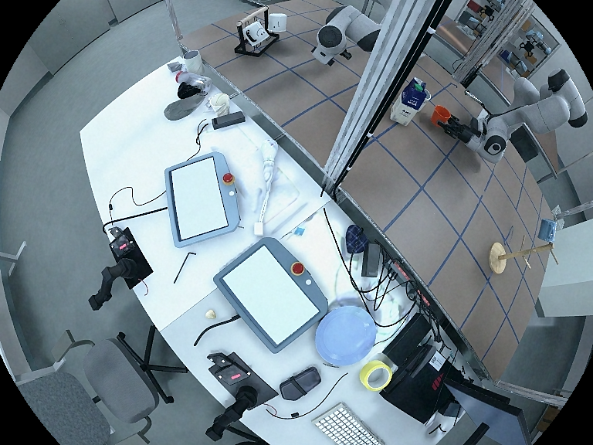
Q1. Say the depth of the keyboard seen at x=337, y=423. [cm] Return JSON.
A1. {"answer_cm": 54.2}

Q2. What distance is the teach pendant seen at x=269, y=282 from the camera at (cm)? Return JSON.
A2. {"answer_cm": 63.0}

Q3. For this image, determine the depth of point x=238, y=331. [cm] Return JSON.
A3. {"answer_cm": 62.2}

Q4. What's the depth of point x=432, y=370 in this frame (cm)? Return JSON.
A4. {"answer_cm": 57.2}

